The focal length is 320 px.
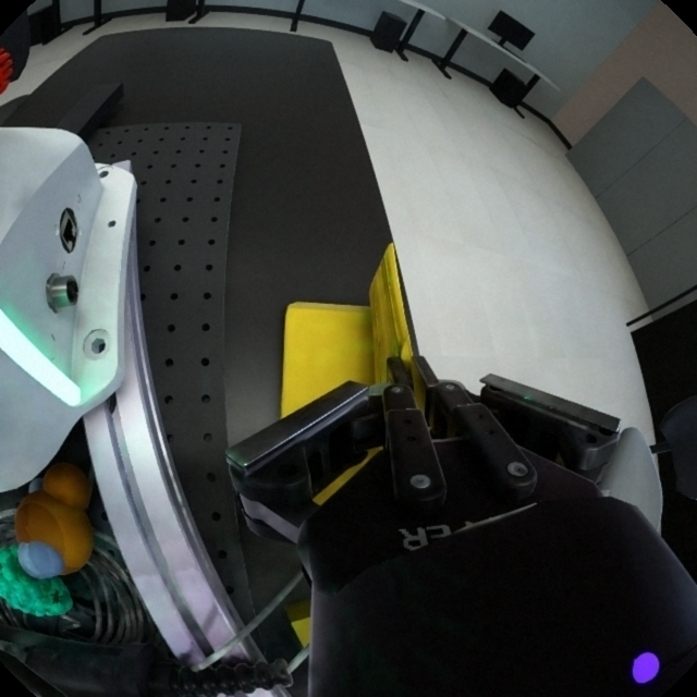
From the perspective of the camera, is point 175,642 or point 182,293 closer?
point 175,642

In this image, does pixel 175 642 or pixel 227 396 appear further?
pixel 227 396

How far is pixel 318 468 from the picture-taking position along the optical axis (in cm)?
10.6

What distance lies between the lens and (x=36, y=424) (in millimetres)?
89

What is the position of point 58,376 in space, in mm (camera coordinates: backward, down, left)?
(-94, 11, 119)

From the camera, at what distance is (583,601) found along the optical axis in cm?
2.0

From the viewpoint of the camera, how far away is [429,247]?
4.575 feet

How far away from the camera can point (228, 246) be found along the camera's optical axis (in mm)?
252

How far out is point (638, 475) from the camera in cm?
66.9

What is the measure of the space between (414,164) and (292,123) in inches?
61.87

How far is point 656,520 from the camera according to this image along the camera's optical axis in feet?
2.129

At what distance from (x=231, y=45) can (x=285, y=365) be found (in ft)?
2.232

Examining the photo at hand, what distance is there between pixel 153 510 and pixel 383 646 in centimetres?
14.9

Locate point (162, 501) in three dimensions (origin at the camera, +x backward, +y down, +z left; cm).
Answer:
(-13.0, 7.6, 9.3)

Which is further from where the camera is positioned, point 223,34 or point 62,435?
point 223,34

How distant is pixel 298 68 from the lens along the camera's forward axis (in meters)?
0.428

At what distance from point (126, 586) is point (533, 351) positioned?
1650 millimetres
